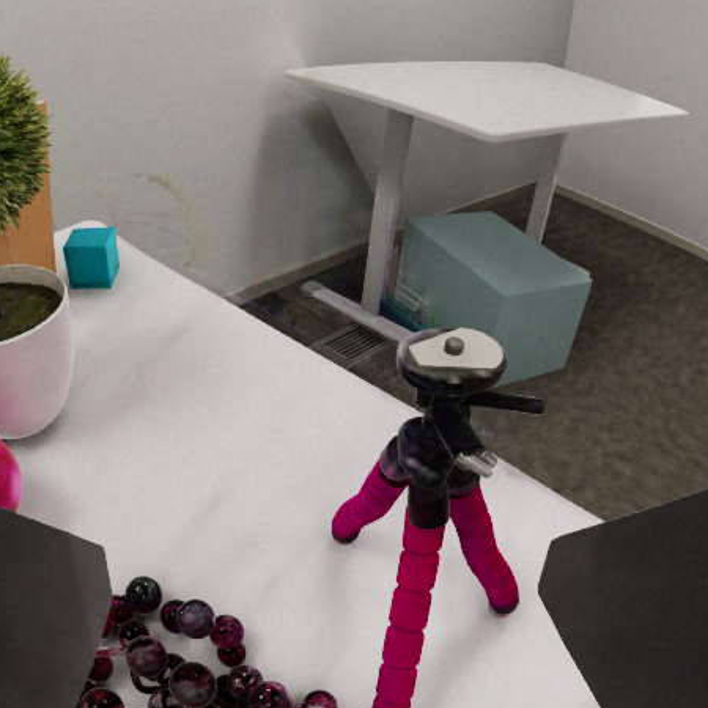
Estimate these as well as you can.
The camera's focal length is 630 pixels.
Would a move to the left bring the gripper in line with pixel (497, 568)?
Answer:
no
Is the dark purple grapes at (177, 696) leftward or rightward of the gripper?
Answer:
left
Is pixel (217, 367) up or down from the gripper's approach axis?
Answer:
down
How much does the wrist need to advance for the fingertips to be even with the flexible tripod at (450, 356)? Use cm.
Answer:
9 centimeters
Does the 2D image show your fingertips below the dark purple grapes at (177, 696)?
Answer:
no
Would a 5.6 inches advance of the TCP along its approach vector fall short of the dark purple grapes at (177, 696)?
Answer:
no
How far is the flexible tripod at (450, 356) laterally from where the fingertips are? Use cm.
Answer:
right 4 centimeters
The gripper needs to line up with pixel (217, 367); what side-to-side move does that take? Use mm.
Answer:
left 48 millimeters
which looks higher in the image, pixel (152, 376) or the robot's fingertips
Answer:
pixel (152, 376)
